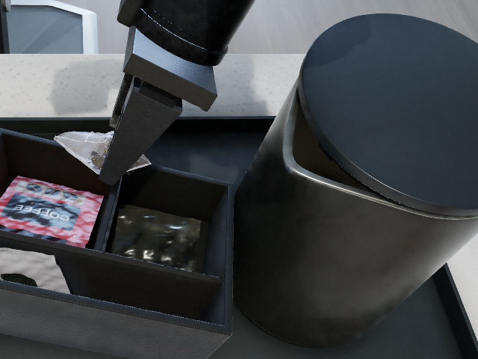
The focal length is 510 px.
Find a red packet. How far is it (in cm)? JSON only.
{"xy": [72, 223], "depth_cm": 32.7}
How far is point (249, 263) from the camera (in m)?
0.314
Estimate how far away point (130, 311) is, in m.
0.255
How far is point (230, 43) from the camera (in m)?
1.742
